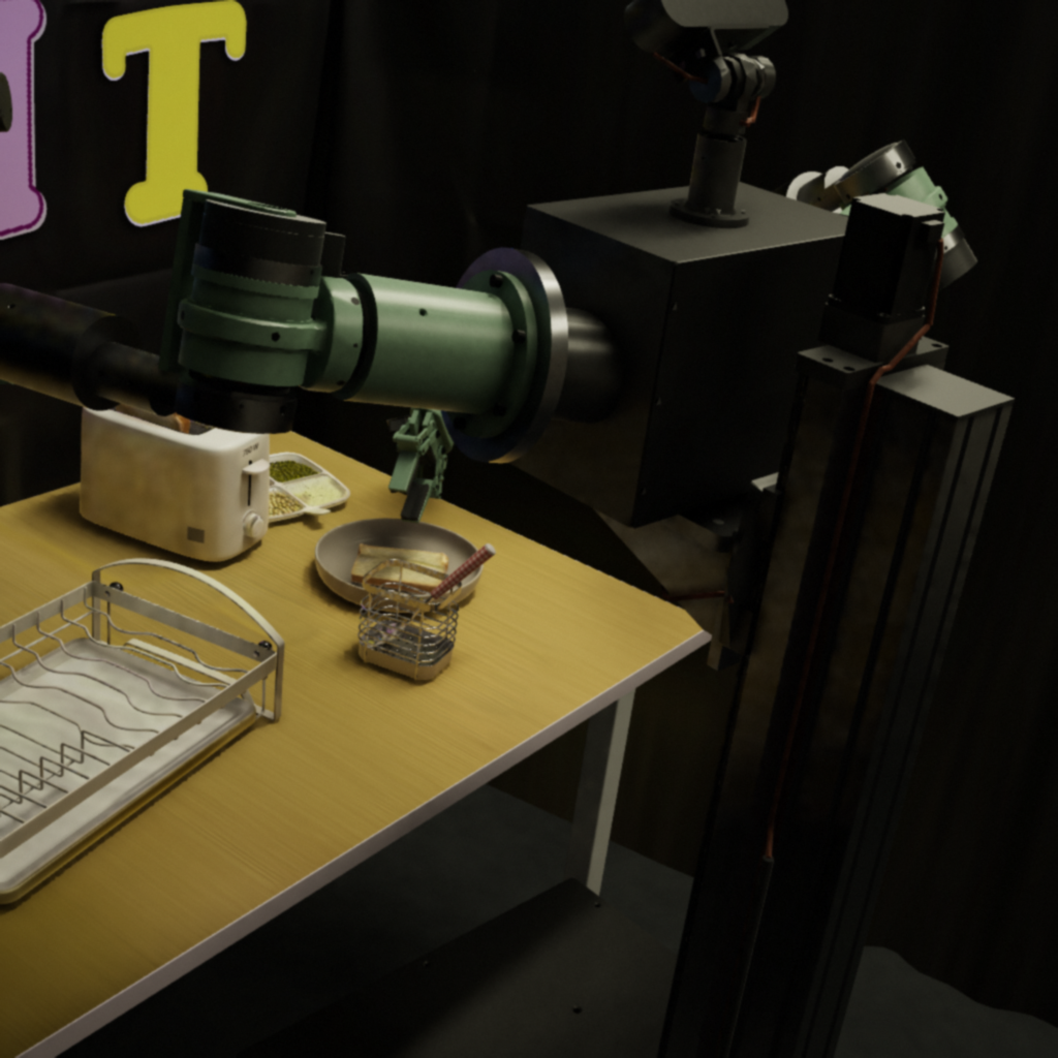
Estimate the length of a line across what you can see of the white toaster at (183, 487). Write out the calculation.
Physical span ≈ 23.7 cm
Endpoints: (80, 470), (268, 502)
Span in the image = √((268 - 80)² + (502 - 470)²) = 191 px
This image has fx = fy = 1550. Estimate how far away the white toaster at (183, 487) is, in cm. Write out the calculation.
Depth = focal length × physical span / span in the image = 1550 × 23.7 / 191 = 192.3 cm
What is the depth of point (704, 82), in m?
1.23
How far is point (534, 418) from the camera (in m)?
1.15
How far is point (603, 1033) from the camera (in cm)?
179.2
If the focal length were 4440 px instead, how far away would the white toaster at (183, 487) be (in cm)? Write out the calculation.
Depth = focal length × physical span / span in the image = 4440 × 23.7 / 191 = 550.9 cm
